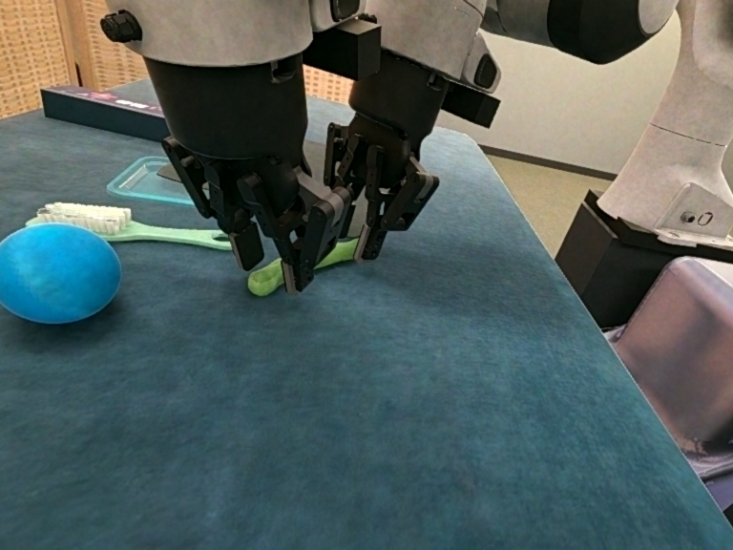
Out of the dark blue box at [134, 116] and point [31, 402], closest to the camera is point [31, 402].
Taking depth into account, the dark blue box at [134, 116] and point [717, 482] are 83.6 centimetres apart.
Looking at point [354, 135] and the blue ball at [86, 274], what sits nearer the lens is the blue ball at [86, 274].
